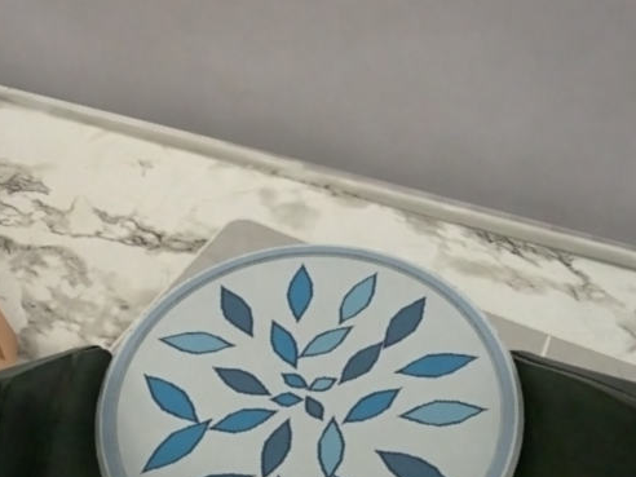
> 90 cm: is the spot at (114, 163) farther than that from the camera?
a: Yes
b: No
b: No
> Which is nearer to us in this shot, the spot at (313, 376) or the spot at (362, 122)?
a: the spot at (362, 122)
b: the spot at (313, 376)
b: the spot at (313, 376)
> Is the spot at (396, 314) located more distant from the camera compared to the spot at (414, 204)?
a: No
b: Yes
a: No
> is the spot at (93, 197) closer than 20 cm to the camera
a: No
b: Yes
a: No
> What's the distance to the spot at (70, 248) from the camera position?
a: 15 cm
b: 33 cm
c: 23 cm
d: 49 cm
b: 33 cm
